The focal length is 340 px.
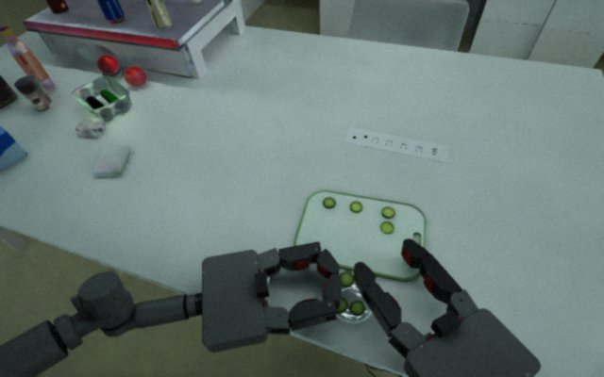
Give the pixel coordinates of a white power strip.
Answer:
(387,140)

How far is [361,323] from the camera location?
67.9cm

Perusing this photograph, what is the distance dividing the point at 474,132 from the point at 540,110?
0.793 ft

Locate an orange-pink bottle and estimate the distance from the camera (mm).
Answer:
[18, 46], 1141 mm

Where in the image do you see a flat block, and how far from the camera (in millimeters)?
(111,160), 990 millimeters

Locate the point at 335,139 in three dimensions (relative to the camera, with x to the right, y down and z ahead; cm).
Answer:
(10.1, -14.9, 102.2)

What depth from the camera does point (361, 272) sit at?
67.0 centimetres

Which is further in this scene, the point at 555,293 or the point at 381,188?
the point at 381,188

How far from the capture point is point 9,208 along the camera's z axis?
0.924 m

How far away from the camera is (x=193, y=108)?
1158 mm

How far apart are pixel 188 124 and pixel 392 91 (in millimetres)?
688

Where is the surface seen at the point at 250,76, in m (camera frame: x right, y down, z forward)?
(-0.191, -0.415, 1.261)

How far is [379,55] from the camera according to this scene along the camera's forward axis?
1.303 metres

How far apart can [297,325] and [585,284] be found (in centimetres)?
60.2

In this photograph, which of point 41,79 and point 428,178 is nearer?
point 428,178

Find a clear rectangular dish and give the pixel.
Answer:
(121, 93)

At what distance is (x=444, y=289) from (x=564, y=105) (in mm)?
834

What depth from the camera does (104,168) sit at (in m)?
0.972

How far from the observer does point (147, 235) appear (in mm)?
843

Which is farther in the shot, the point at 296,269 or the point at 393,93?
the point at 393,93

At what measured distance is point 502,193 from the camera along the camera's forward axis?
86.0cm
